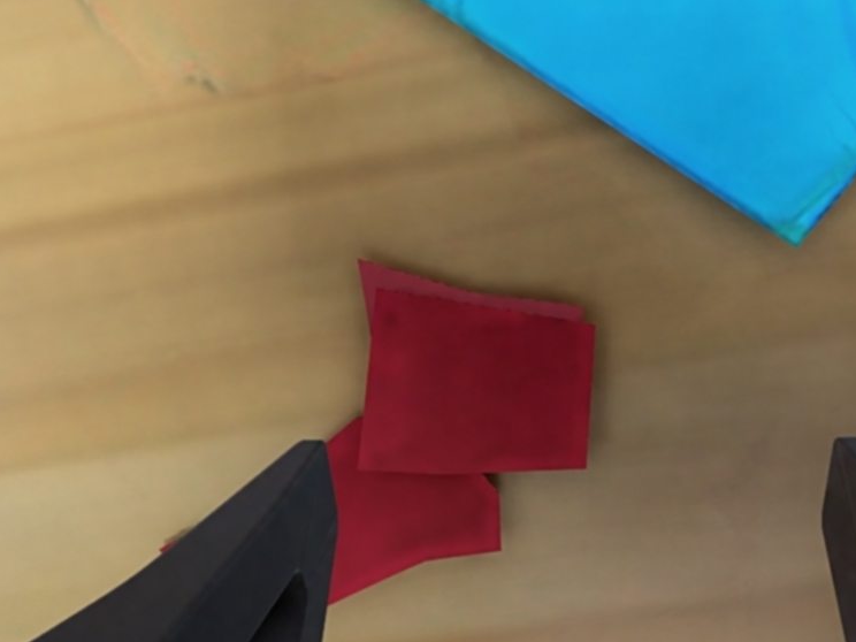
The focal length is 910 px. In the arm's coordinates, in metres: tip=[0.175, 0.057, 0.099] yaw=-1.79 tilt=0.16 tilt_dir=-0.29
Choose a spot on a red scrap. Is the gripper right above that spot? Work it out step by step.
Red scrap: at (427, 406)
Spot straight below the gripper: (564, 294)
Error right in the image ≈ -0.025 m
Error up in the image ≈ -0.020 m
Image right, in the arm's axes = (cos(yaw), sin(yaw)) = (cos(-1.79), sin(-1.79)) = (-0.217, -0.976)
Image up, in the arm's axes = (-sin(yaw), cos(yaw)) = (0.976, -0.217)
Move = error right × image right + error up × image up = -0.025 × (-0.217, -0.976) + (-0.020) × (0.976, -0.217) = (-0.014, 0.029) m
Goal = tip + move = (0.175, 0.057) + (-0.014, 0.029) = (0.161, 0.086) m
Distance to move = √((-0.014)² + 0.029²) = 0.032 m
Lined up (within 0.02 m)? 0.032 ≥ 0.02, so no
